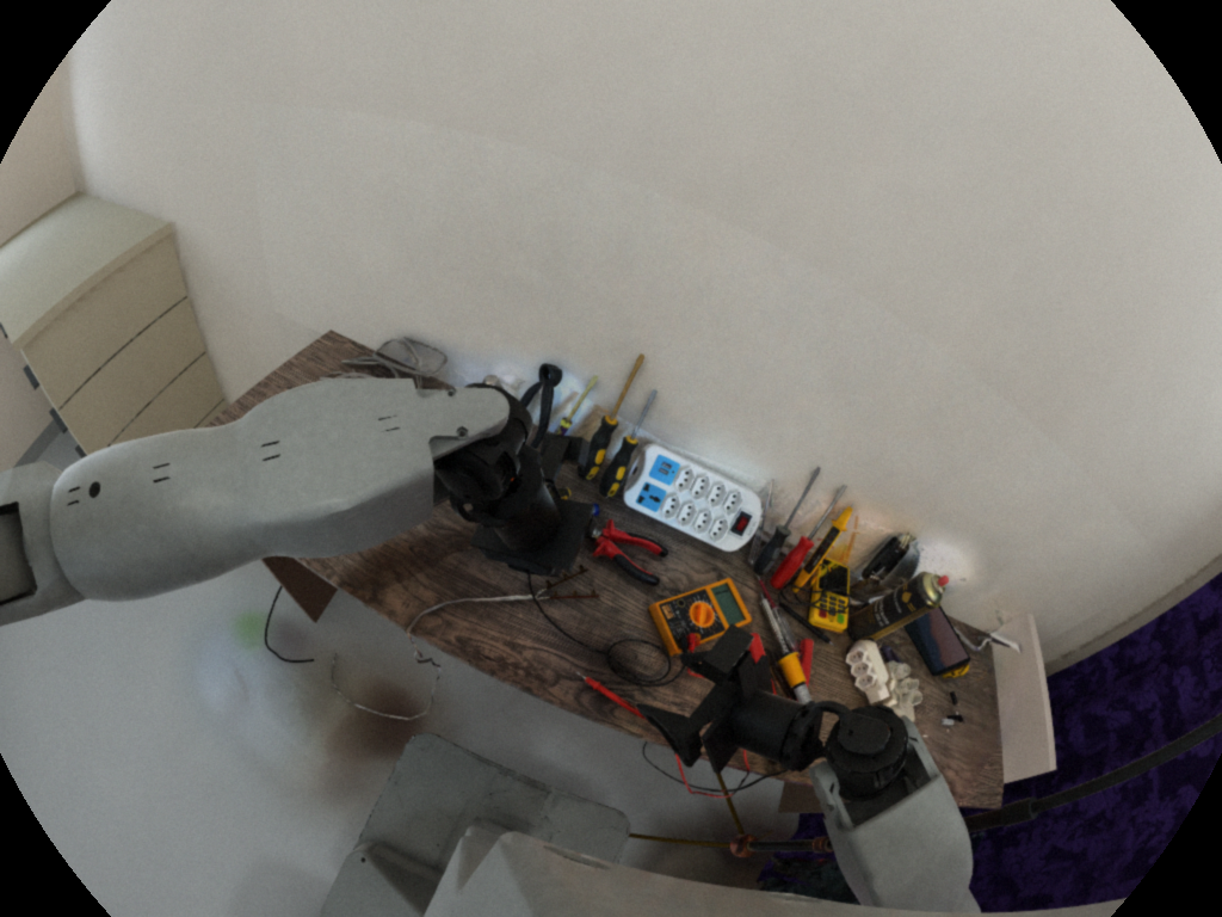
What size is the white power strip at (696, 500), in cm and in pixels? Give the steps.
Real size ≈ 20.1 cm
Edges: (630, 469), (756, 529)
Size in pixels = sqrt((756 - 630)^2 + (529 - 469)^2) = 140 px
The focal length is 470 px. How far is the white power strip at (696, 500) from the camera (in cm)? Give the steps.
Distance = focal length * real size / size in pixels = 470 * 20.1 / 140 = 67.5 cm
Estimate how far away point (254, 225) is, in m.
0.586
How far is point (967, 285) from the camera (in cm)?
35.7
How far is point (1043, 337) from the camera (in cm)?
34.7
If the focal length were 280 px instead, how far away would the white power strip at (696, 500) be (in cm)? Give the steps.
Distance = focal length * real size / size in pixels = 280 * 20.1 / 140 = 40.2 cm
